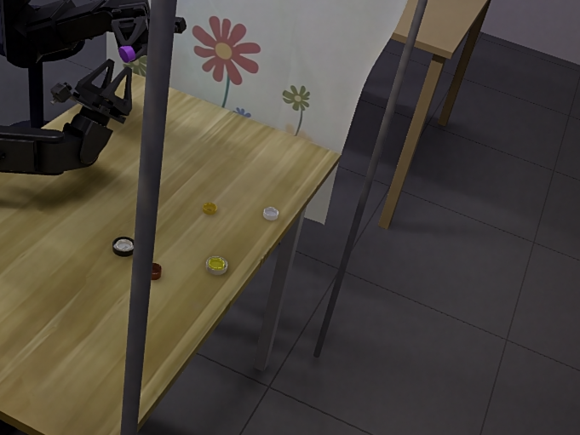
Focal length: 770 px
At what distance from the camera does the spot at column 444, row 340 appear (centimeters)? Number only.
Answer: 249
which of the spot at column 529, row 340 and the spot at column 390, row 156 does the camera see from farther away
Answer: spot at column 390, row 156
Camera distance of the spot at column 203, row 389 (centimeters)? Number only.
Answer: 216
Next, the distance between the spot at column 390, row 156 and the spot at column 529, row 340. In centimeters, please. Number only.
Answer: 107
How far is the spot at column 81, row 145 from me, looking through this camera (centimeters)? Number only.
Answer: 145
how far apart the spot at column 203, row 389 and the spot at column 233, row 375
In centimeters, please. Number only.
Answer: 10
